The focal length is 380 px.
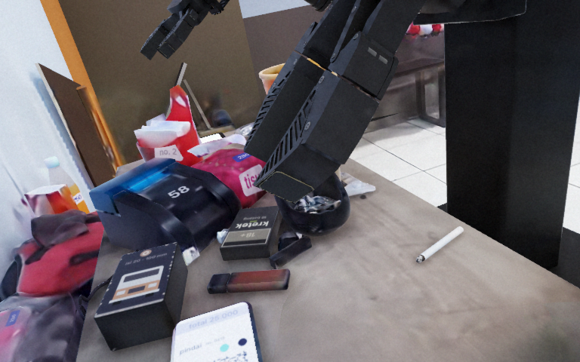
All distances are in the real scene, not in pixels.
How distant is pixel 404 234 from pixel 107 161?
187.7 centimetres

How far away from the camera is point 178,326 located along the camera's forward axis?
0.327 meters

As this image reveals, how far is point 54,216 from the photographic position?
0.932 meters

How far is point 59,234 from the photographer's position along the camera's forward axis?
873 millimetres

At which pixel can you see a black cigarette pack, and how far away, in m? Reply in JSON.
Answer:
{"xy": [245, 231], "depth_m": 0.437}

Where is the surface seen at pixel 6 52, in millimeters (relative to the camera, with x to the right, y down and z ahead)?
(-936, -425, 1245)

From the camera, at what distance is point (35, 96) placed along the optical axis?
137.4cm

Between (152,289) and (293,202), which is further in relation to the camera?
(152,289)

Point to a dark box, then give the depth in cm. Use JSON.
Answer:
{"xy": [118, 332], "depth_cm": 31.9}

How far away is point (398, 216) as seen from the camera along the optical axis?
0.437 metres

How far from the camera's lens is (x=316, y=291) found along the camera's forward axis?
1.144ft

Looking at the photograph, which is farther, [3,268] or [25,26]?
[25,26]

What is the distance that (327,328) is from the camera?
30.7 cm

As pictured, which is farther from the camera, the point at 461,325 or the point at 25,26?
the point at 25,26

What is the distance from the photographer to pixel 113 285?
34.8cm

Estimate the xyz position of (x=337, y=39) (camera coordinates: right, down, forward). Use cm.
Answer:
(3.0, -8.9, 23.6)

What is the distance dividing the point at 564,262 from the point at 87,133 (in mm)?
1827

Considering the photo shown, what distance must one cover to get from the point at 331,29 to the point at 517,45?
49.2 centimetres

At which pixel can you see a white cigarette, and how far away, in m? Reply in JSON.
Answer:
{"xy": [433, 250], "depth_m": 0.363}

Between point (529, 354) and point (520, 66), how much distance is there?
0.500 m
